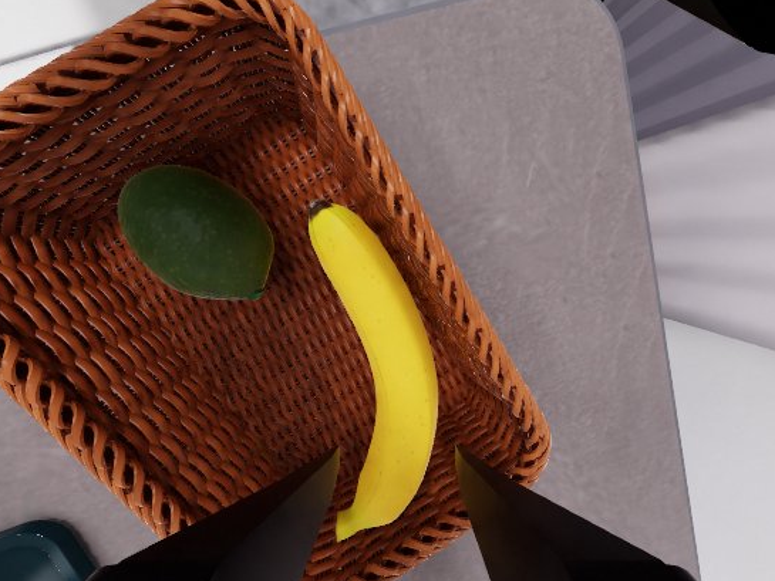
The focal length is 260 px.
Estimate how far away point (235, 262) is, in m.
0.122
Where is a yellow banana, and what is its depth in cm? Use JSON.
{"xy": [376, 289], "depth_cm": 14.4}
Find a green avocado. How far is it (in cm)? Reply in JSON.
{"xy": [158, 219], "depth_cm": 11.0}
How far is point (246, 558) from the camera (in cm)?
6.4
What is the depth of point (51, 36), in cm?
15.0
